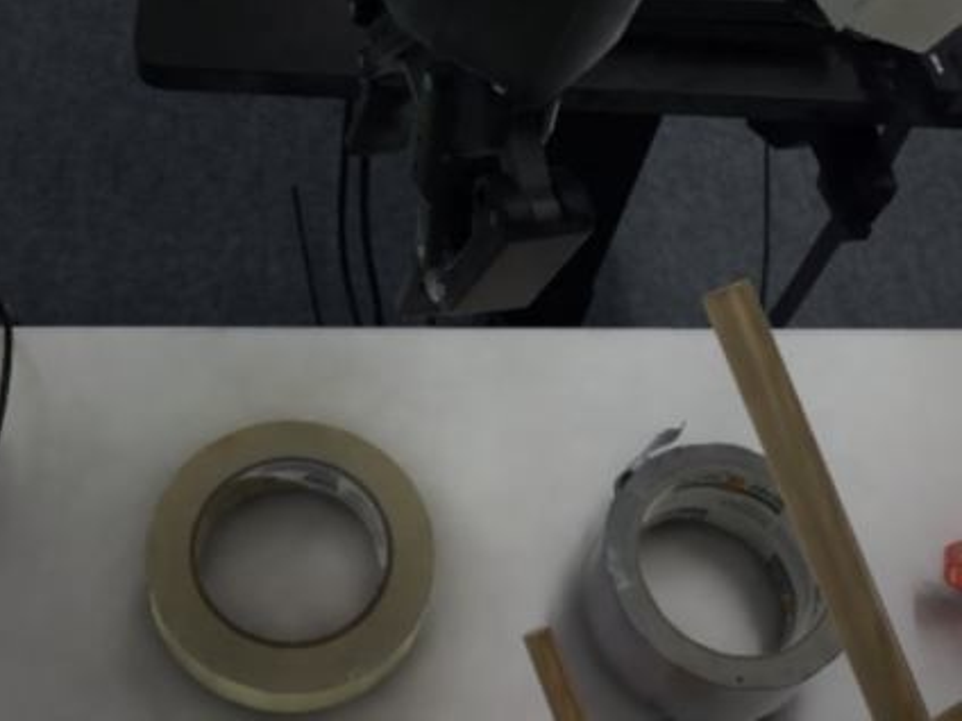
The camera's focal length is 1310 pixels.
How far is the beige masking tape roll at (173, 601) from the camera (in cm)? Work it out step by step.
Actual span ≈ 11.9 cm
Edges: (290, 420), (290, 711)
Apparent span = 711 - 420 = 291 px
Depth = focal length * actual span / apparent span = 1310 * 11.9 / 291 = 53.6 cm
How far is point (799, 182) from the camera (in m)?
1.65
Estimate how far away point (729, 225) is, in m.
1.61
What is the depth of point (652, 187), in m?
1.63
